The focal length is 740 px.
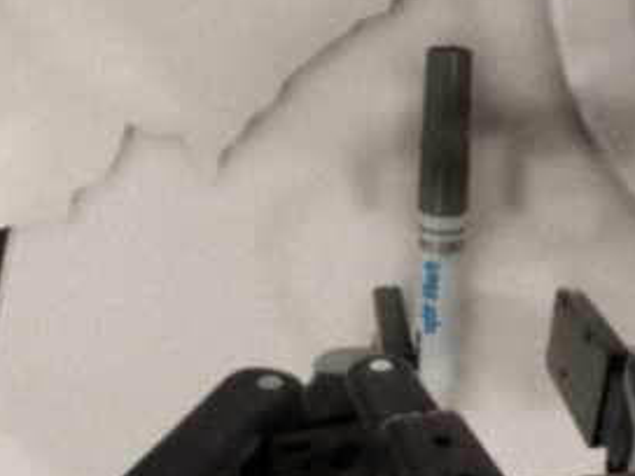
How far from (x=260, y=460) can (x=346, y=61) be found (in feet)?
0.393

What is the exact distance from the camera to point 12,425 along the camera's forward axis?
9.63 inches

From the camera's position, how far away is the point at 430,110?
19.2 cm

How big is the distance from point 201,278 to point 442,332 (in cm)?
7.4

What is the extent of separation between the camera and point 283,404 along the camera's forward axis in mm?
115

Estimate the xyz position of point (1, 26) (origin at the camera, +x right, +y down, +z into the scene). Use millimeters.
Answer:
(-92, -60, 194)

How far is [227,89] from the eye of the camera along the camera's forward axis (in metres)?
0.200

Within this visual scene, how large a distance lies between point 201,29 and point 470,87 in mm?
75

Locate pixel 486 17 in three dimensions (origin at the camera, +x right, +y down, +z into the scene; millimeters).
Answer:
(47, -61, 195)

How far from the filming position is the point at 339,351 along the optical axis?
0.142 meters

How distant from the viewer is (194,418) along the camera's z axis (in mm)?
109

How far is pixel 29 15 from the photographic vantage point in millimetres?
193

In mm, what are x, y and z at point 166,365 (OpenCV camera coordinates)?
(-49, 41, 234)

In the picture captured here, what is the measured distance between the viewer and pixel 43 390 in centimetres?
23.9

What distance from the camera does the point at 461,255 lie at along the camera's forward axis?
0.675ft
